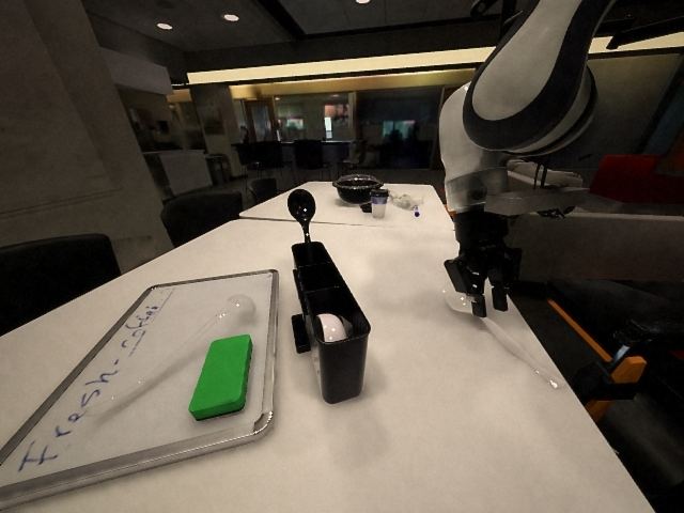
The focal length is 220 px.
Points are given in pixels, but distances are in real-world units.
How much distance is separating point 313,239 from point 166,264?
1.375ft

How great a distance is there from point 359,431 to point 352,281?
302mm

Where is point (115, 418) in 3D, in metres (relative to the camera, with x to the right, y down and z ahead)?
(-0.267, 0.191, 0.264)

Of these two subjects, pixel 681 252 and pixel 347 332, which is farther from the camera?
pixel 681 252

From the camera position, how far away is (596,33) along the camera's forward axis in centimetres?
52.9

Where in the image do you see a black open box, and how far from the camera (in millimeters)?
[332,292], 318 millimeters

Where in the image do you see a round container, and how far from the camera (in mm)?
(342, 181), 1076 mm

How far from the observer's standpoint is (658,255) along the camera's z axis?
125.5 centimetres

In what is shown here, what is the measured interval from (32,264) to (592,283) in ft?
4.267

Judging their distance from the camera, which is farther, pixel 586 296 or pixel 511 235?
pixel 511 235

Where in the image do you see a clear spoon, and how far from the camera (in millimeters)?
(526, 356), 333 millimeters

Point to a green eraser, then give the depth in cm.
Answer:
(234, 354), 31.0 cm

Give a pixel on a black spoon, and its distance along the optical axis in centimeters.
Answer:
(299, 211), 47.4 centimeters

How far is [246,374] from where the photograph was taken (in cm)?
29.3

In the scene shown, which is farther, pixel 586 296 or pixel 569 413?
pixel 586 296

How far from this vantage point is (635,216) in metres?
1.232

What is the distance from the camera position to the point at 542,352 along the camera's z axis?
13.52 inches

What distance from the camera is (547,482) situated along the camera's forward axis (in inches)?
8.49

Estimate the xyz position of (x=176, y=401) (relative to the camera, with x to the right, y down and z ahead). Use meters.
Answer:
(-0.206, 0.181, 0.280)

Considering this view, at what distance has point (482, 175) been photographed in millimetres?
324

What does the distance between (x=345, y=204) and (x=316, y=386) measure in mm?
934

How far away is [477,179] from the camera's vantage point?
0.326 metres
